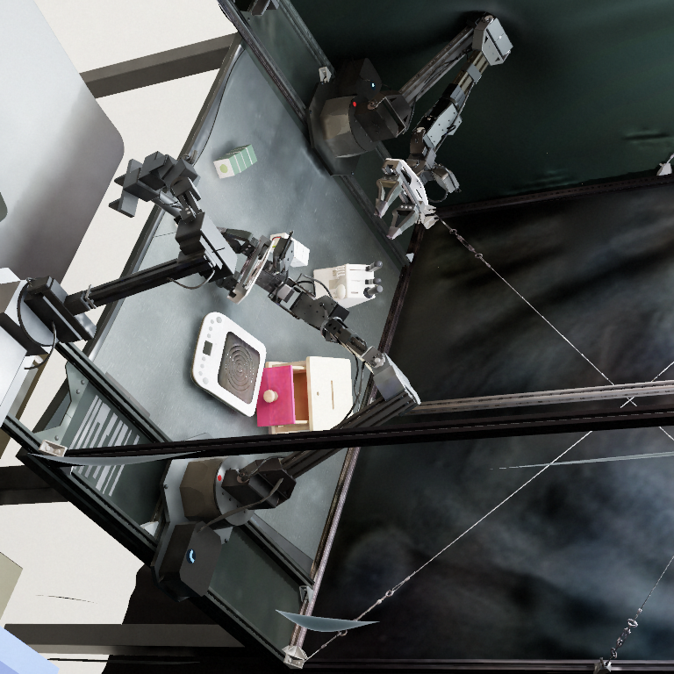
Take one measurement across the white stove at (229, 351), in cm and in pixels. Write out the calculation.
Physical size ~ 15.5 cm
Edges: (220, 400), (235, 323)
Size in pixels = sqrt((235 - 220)**2 + (400 - 323)**2) = 78 px
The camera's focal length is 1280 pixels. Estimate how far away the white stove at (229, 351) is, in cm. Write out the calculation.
Depth = focal length * physical size / size in pixels = 1280 * 15.5 / 78 = 254.4 cm
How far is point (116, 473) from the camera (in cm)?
216.0
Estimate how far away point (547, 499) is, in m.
2.521
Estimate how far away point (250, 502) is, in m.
2.253
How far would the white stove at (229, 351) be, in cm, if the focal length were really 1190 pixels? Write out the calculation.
Depth = focal length * physical size / size in pixels = 1190 * 15.5 / 78 = 236.5 cm
